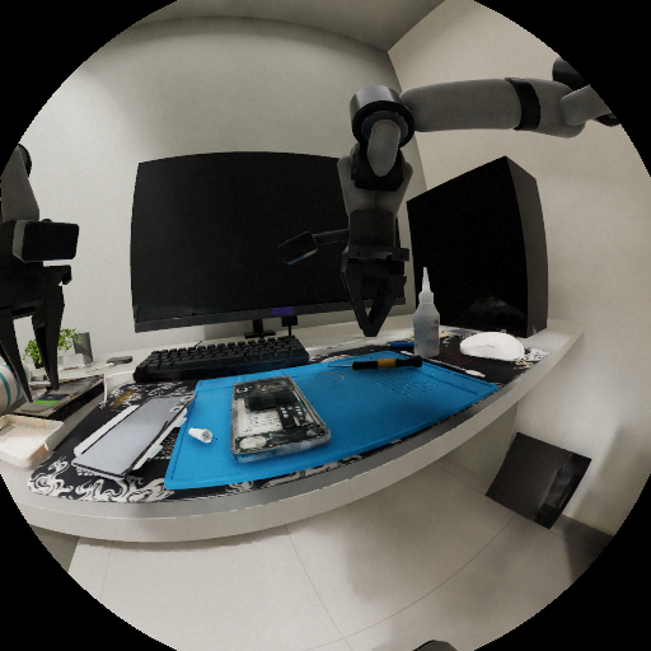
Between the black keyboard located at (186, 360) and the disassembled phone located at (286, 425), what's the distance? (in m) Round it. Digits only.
0.25
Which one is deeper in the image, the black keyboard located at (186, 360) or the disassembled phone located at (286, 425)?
black keyboard
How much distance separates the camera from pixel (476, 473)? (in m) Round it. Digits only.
0.90
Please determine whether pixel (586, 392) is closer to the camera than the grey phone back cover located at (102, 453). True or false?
False.
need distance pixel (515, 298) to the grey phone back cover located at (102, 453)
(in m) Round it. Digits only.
0.70
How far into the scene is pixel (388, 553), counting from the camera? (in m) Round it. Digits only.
0.59
